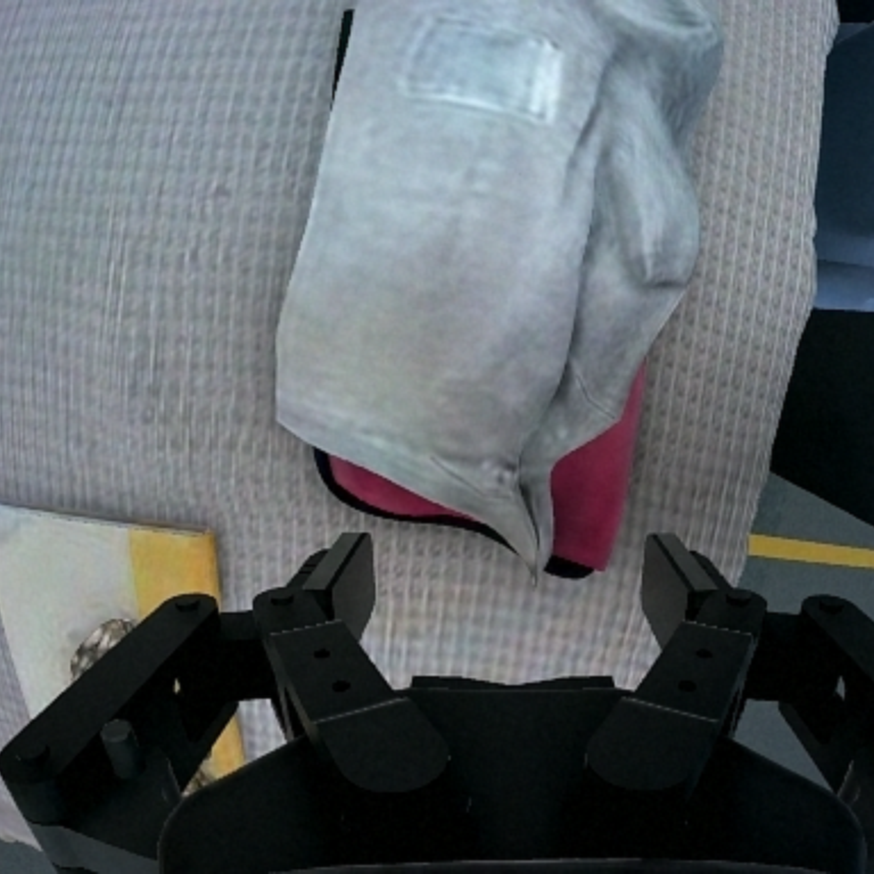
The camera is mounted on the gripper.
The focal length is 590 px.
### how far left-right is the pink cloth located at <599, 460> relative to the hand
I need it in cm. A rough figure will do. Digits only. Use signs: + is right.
4

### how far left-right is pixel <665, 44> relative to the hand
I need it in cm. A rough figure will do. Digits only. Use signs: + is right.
6

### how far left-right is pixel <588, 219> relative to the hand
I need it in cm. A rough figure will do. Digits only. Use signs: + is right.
3

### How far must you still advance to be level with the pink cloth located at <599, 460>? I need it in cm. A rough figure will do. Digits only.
10

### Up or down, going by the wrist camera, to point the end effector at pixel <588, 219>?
up

